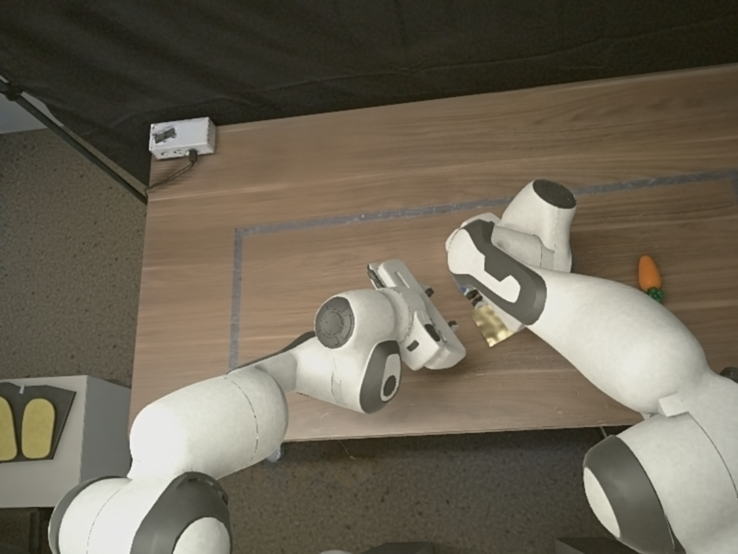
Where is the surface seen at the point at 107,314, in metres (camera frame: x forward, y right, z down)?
(2.430, -0.965, 0.140)

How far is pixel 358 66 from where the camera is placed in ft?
4.652

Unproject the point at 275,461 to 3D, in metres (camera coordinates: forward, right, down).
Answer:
(2.126, -0.302, 0.594)

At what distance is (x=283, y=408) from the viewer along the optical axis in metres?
0.775

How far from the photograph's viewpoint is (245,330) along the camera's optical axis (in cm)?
138.5

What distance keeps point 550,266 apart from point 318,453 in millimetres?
1421

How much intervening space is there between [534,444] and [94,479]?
5.209 feet

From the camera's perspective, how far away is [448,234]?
1.379 m

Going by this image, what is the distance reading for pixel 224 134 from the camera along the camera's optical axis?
5.094ft

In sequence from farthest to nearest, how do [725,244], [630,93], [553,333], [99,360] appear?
[99,360] → [630,93] → [725,244] → [553,333]

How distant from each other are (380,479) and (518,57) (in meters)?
1.332

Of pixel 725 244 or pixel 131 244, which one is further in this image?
pixel 131 244

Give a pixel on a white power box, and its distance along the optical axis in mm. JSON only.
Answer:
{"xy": [199, 139], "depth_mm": 1503}

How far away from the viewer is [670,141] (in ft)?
4.471

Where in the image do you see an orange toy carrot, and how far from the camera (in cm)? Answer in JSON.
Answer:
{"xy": [653, 282], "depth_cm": 123.9}

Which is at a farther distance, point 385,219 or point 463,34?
point 385,219

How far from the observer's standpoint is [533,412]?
1.236m

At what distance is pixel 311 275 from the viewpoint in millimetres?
1400

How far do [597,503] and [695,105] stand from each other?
3.504 feet
